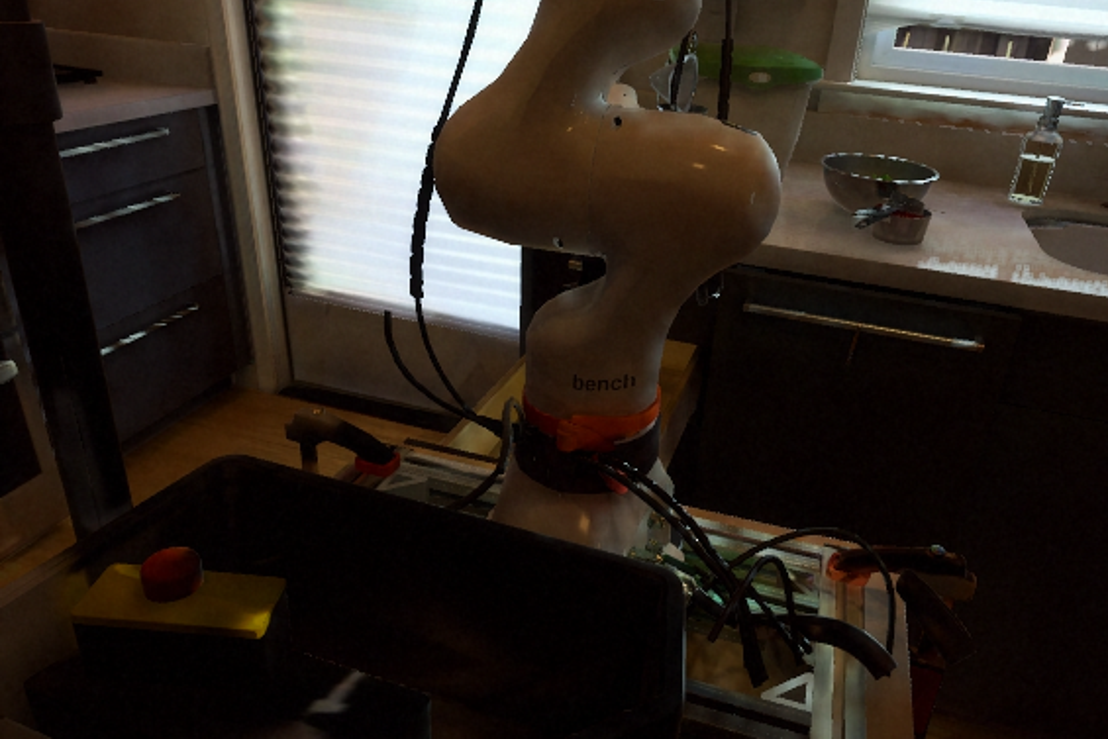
Does the box located at [199, 643] stretch wider than 20 centimeters?

No.

How much distance separates the camera from the box located at [199, 643]?

Around 43.8 centimeters.

If you measured straight from the drawer located at [99, 169] to the box located at [199, 643] with a ruler, what would you get?

Around 176.4 centimeters.

